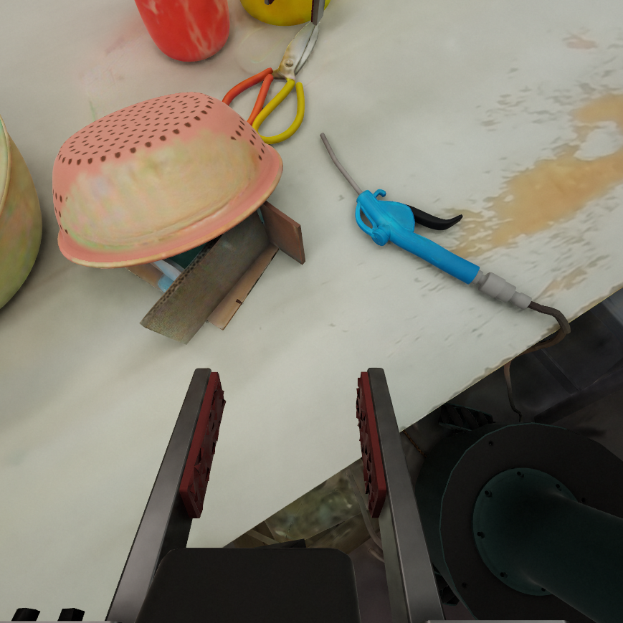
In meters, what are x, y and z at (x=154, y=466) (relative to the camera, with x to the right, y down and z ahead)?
(-0.153, 0.151, 0.355)

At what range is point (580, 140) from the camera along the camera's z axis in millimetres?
463

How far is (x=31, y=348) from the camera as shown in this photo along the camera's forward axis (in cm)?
38.7

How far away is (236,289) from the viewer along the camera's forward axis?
0.403m

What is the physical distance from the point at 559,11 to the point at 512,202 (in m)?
0.312

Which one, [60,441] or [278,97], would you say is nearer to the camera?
[60,441]

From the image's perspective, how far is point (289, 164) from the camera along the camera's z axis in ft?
1.482

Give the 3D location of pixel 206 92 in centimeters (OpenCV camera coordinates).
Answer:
(-13.5, -27.9, 48.1)

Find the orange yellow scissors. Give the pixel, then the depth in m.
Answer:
[289, 68], 0.483 m

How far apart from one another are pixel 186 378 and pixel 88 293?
0.148 m

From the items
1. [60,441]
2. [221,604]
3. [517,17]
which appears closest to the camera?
[221,604]

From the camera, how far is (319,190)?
0.442 m

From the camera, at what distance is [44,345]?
38.8cm

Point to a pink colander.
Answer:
(213, 162)

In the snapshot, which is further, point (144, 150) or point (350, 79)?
point (350, 79)

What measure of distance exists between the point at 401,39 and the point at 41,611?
0.751m

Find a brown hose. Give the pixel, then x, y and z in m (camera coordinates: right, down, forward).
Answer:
(559, 317), at (0.252, 0.007, 0.377)

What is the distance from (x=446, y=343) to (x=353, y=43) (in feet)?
1.367

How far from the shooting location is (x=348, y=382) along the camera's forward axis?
1.243 feet

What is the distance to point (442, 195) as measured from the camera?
1.445 feet

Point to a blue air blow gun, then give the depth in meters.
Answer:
(384, 213), 0.411 meters
